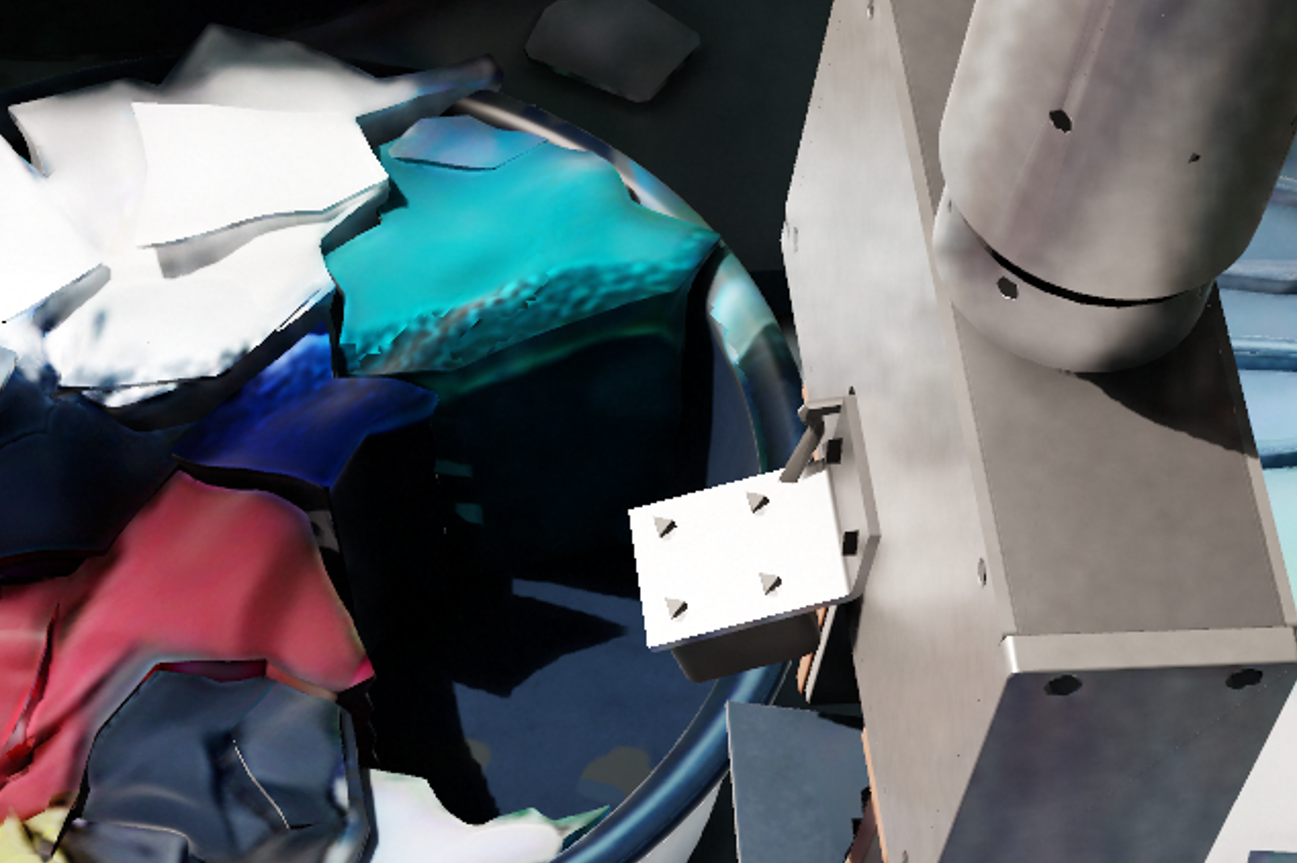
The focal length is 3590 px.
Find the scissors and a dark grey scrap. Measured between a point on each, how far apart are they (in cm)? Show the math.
Scissors: pixel (1275, 352), depth ≈ 90.6 cm
Dark grey scrap: pixel (590, 31), depth ≈ 95.9 cm
Offset in the image plane ≈ 20.2 cm
Depth offset = 95.9 − 90.6 = 5.3 cm
Straight-line distance = √(offset in the image plane² + depth offset²) = √(20.2² + 5.3²) = 20.9 cm
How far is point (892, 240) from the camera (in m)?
0.549
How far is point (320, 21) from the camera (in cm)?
96.1
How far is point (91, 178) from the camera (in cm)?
81.7
